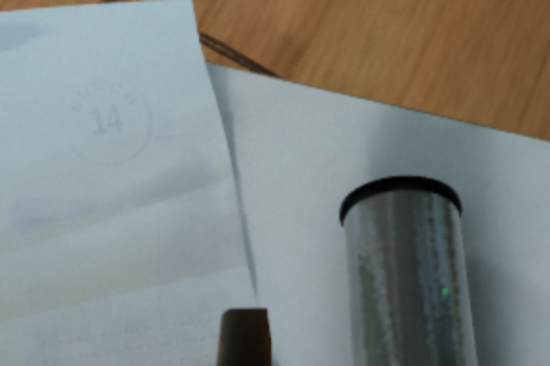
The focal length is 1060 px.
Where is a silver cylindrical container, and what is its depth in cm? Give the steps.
Position in the image: (410, 355)
Edge pixels: (351, 351), (474, 341)
Size in the image = √((474 - 351)² + (351 - 341)²) = 123 px
Physical size ≈ 3.1 cm
Depth = focal length × physical size / size in the image = 1060 × 3.1 / 123 = 26.7 cm
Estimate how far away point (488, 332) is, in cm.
29.3
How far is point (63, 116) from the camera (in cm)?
34.3
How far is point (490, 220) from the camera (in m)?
0.312
